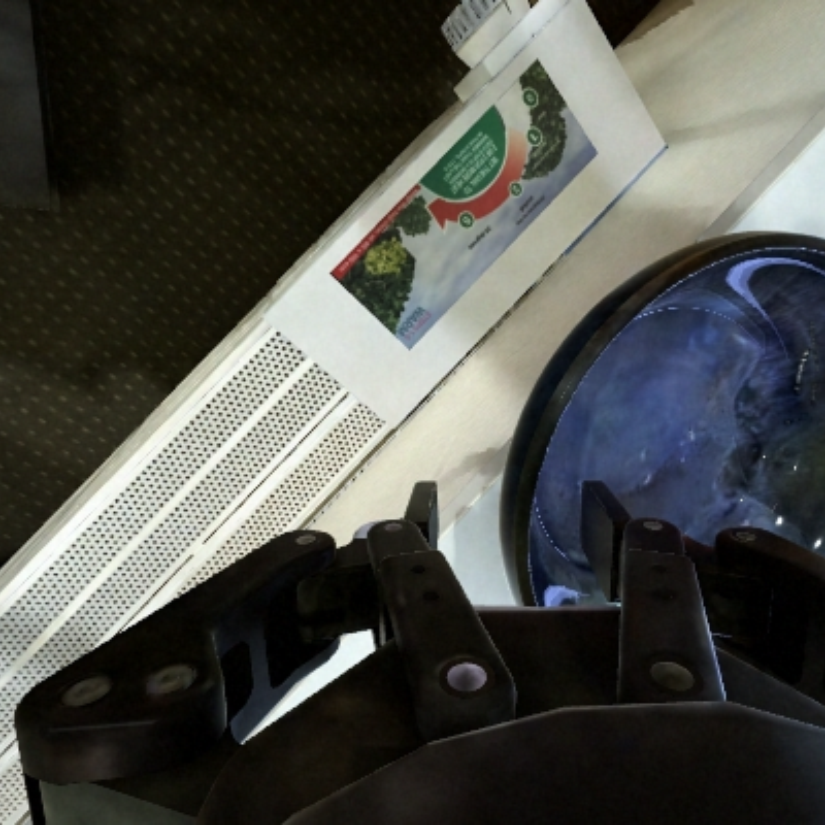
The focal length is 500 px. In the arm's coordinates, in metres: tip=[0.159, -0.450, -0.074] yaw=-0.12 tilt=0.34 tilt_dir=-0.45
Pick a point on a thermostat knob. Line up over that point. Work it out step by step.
Thermostat knob: at (473, 15)
Going straight down, the gripper lands at: (499, 496)
Offset right in the picture ≈ 0.067 m, after correcting for the viewing angle (in raw pixels, the point is left of the landing spot)
Offset up in the picture ≈ 0.234 m
Picture right, in the arm's axes = (cos(yaw), sin(yaw)) = (cos(-0.12), sin(-0.12)) = (0.993, -0.120)
Picture up, in the arm's axes = (-sin(yaw), cos(yaw)) = (0.120, 0.993)
Move = offset right × picture right + offset up × picture up = 0.067 × (0.993, -0.120) + 0.234 × (0.120, 0.993) = (0.095, 0.224) m
Goal = tip + move = (0.159, -0.450) + (0.095, 0.224) = (0.254, -0.226) m
Length of the move = √(0.095² + 0.224²) = 0.243 m
Lined up before moving (within 0.02 m)? 0.243 ≥ 0.02, so no
